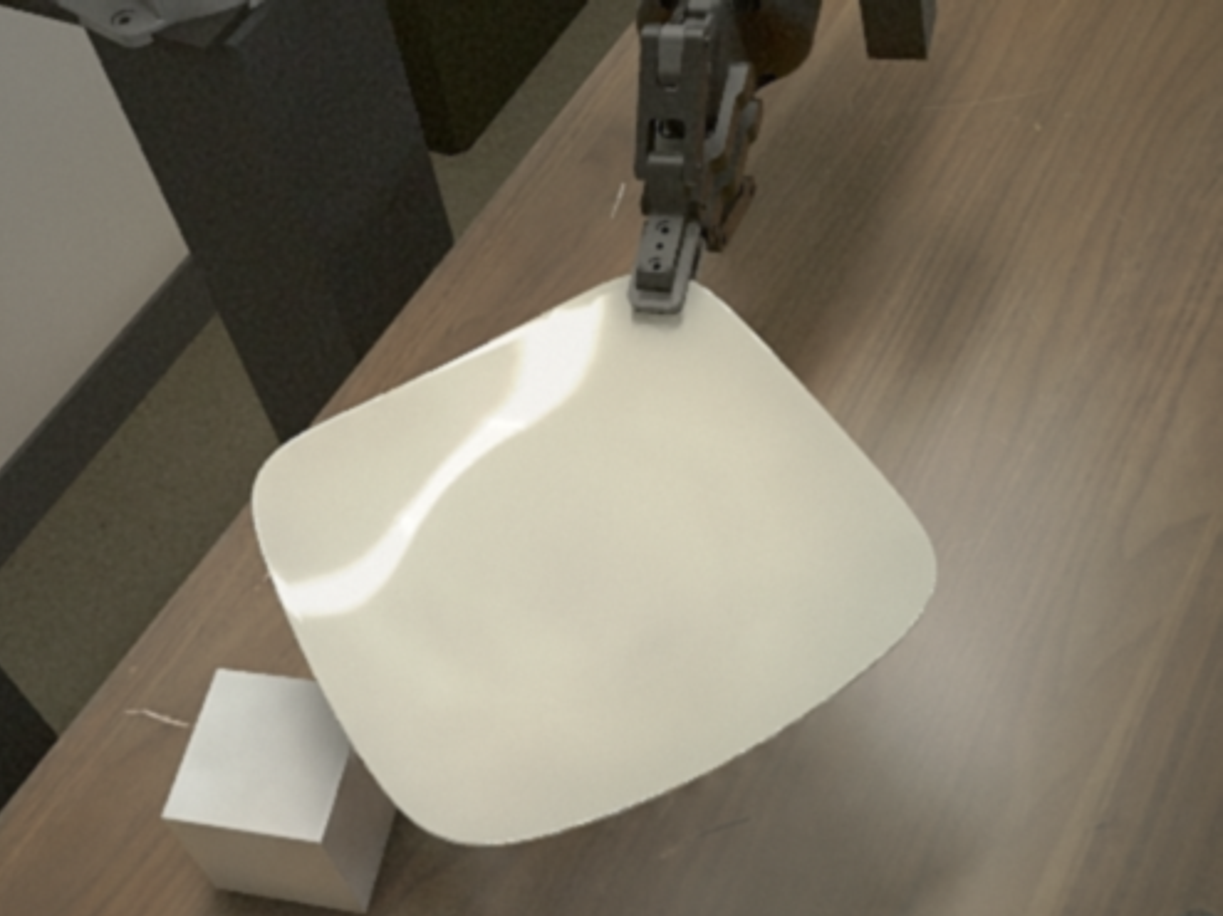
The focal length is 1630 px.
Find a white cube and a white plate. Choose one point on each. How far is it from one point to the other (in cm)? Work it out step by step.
White cube: at (290, 805), depth ≈ 60.5 cm
White plate: at (513, 503), depth ≈ 62.7 cm
Difference across the image ≈ 14.0 cm
Depth difference = 62.7 - 60.5 = 2.2 cm
Distance = sqrt(difference across the image^2 + depth difference^2) = sqrt(14.0^2 + 2.2^2) = 14.2 cm
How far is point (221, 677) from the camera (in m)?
0.646
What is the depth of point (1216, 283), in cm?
73.6
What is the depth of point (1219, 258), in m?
0.744
